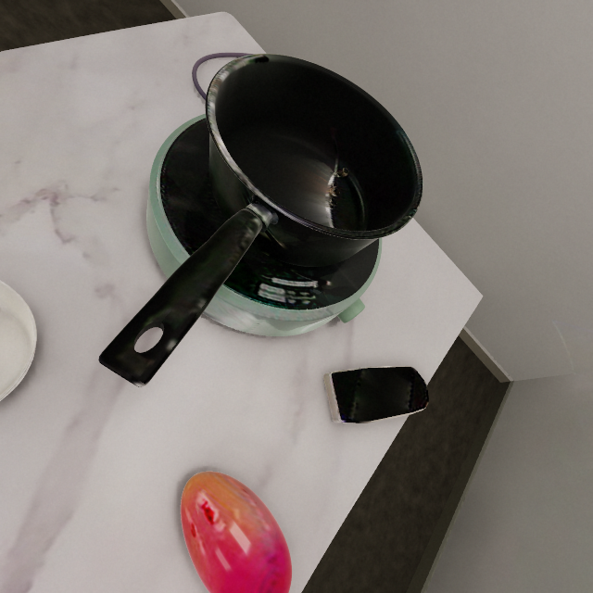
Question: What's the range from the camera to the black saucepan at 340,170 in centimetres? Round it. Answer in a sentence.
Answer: Along the camera's viewing axis, the black saucepan at 340,170 is 40cm out.

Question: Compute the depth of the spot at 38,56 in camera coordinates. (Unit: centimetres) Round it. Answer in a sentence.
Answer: Looking through the camera, the spot at 38,56 is about 38cm away.

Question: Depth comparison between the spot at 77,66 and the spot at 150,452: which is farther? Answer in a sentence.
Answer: Looking at the spot at 77,66 and the spot at 150,452, the one further back is the spot at 77,66.

